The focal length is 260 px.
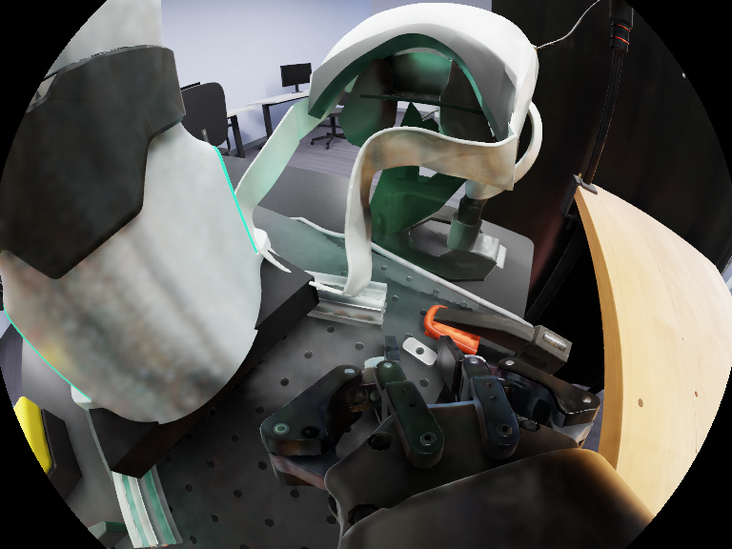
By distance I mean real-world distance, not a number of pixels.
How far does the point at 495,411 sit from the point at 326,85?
200mm

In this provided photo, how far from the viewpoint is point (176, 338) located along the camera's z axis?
0.083m

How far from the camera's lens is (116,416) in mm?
79

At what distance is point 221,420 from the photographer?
132mm

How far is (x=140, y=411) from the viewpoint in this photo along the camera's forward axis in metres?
0.078

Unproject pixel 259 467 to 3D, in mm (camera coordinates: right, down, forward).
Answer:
(-63, 114, 115)

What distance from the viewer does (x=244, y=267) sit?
131mm

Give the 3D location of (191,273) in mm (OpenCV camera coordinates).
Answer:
(-70, -1, 88)

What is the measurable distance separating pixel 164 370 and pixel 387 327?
146mm

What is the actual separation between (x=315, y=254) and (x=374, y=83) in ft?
0.526

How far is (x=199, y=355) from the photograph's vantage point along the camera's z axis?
9.4cm

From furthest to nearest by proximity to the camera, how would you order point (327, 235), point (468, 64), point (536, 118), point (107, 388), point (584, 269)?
1. point (584, 269)
2. point (327, 235)
3. point (536, 118)
4. point (468, 64)
5. point (107, 388)

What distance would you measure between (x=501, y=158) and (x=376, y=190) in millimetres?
149

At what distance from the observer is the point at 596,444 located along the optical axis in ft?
2.152

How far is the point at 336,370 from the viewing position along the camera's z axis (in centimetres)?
11.5

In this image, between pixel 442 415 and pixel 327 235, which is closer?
pixel 442 415

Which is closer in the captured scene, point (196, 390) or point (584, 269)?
point (196, 390)
